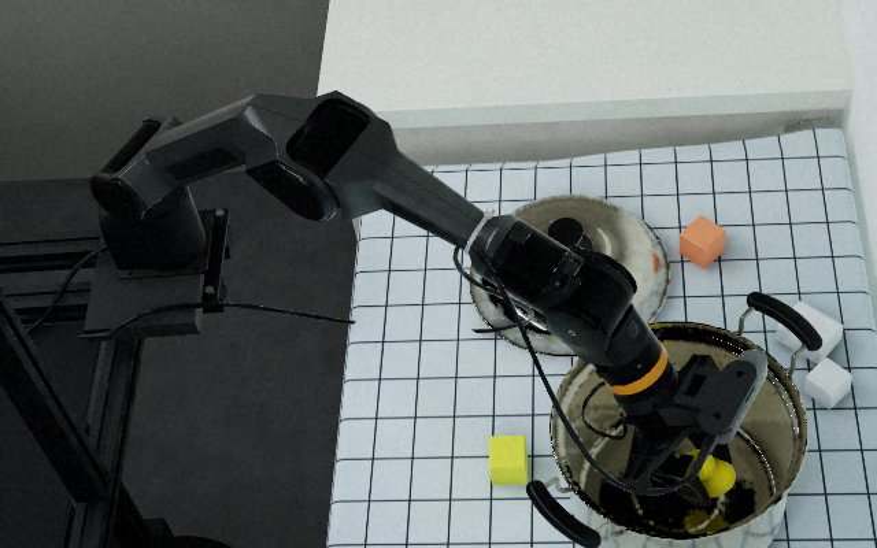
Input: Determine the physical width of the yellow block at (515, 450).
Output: 0.04 m
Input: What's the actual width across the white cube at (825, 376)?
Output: 0.04 m
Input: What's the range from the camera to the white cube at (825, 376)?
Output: 1.40 m
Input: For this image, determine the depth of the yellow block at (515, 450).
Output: 1.38 m
